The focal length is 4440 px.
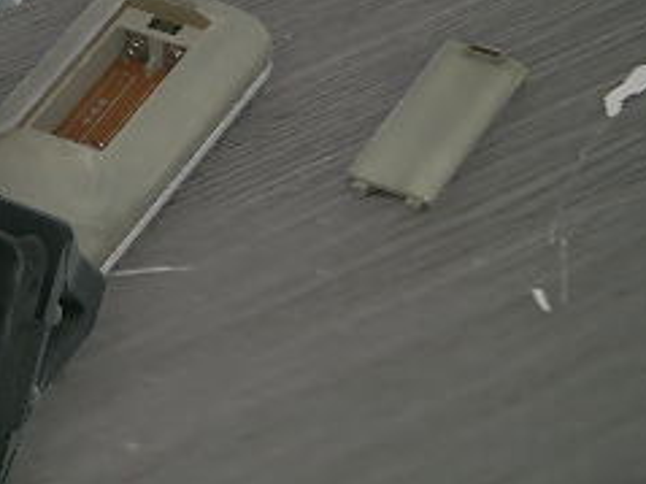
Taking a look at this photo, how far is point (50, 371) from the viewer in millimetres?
1042

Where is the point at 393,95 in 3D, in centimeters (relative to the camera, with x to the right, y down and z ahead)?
(1.8, -3.7, 114.0)

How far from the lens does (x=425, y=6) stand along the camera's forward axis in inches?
46.01

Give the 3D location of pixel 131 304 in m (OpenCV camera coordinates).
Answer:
(-0.047, 0.015, 1.077)

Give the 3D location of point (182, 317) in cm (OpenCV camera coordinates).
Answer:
(-3.4, 1.8, 107.4)

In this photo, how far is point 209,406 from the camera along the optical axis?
3.445 ft

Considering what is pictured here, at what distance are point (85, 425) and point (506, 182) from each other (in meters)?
0.137

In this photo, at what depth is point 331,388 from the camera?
3.464 ft

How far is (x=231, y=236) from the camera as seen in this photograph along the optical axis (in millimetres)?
1097

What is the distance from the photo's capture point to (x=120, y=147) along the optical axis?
109.0 centimetres

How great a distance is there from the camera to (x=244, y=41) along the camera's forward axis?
1128mm

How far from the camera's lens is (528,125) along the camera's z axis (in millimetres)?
1132

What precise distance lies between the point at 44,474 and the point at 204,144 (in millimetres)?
116

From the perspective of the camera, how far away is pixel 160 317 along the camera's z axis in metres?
1.074
